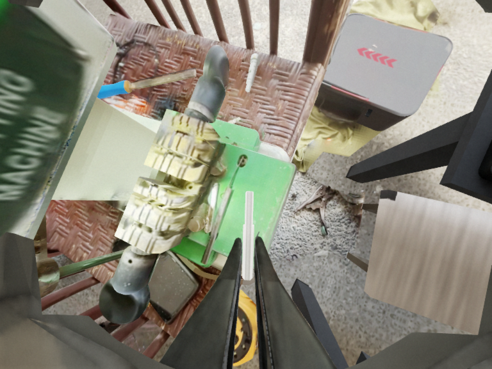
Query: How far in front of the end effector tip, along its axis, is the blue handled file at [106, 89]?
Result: 266 millimeters
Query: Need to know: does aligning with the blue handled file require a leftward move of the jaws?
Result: yes
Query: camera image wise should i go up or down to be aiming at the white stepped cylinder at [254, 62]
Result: up
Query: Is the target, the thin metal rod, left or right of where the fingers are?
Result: left
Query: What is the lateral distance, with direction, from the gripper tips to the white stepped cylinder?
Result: right: 2 millimeters
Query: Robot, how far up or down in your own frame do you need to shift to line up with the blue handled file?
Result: up: 99 millimeters
